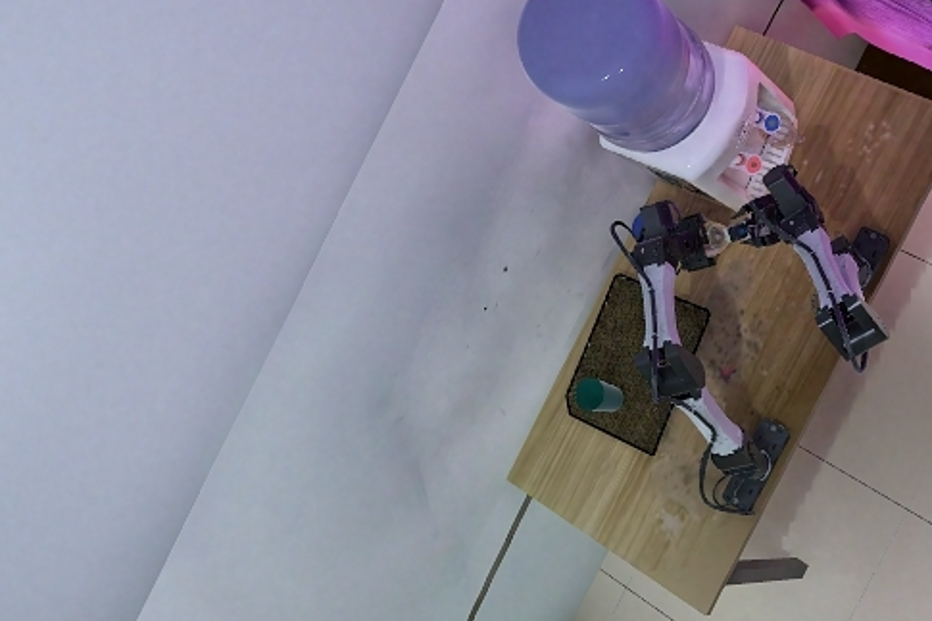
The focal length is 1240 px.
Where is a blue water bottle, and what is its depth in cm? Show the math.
Position in the image: (588, 54)
Opposite edges: (564, 108), (666, 6)
Size in pixels = sqrt((666 - 564)^2 + (108 - 6)^2) = 144 px
Real size: about 26.2 cm
Distance = focal length * real size / size in pixels = 1240 * 26.2 / 144 = 225.6 cm
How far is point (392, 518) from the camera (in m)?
2.674
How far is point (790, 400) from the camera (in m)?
2.681
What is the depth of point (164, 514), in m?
2.136
